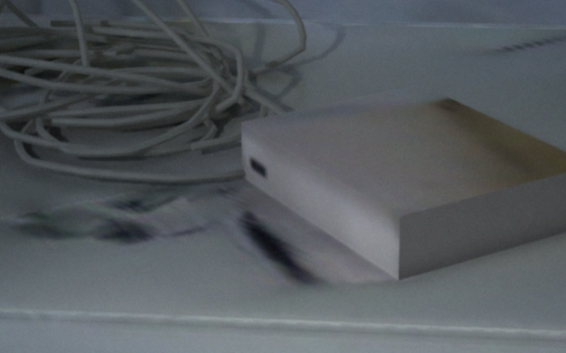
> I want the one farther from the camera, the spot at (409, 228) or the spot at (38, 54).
The spot at (38, 54)
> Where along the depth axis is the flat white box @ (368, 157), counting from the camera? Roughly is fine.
62 cm
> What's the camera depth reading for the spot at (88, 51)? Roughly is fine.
79 cm
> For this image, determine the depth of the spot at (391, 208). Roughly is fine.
57 cm
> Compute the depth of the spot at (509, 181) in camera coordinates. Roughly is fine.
59 cm
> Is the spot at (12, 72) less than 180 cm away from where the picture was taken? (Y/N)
Y
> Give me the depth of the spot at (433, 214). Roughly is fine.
57 cm
